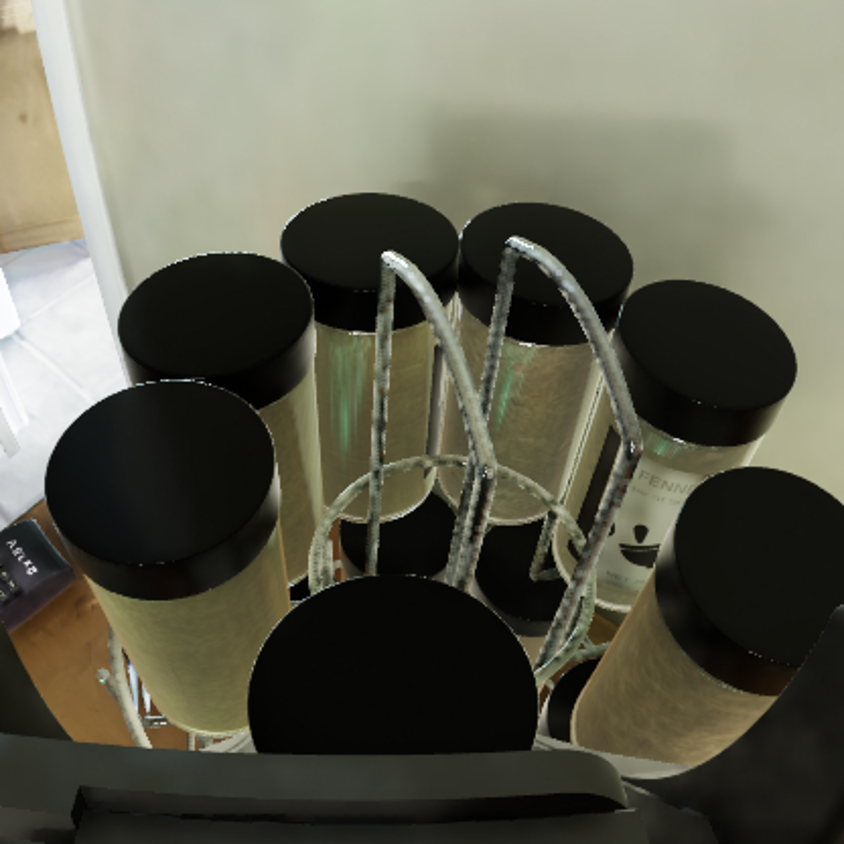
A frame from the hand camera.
In the wrist image, what vertical offset does the seasoning rack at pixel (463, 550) have from the end effector's pointing axis?
=> 46 mm up
In the wrist image, what vertical offset does the spot at pixel (149, 522) have from the end effector's pointing axis?
=> 51 mm up
What's the lateral misalignment of the seasoning rack relative to the jaws?
=> 13 mm right
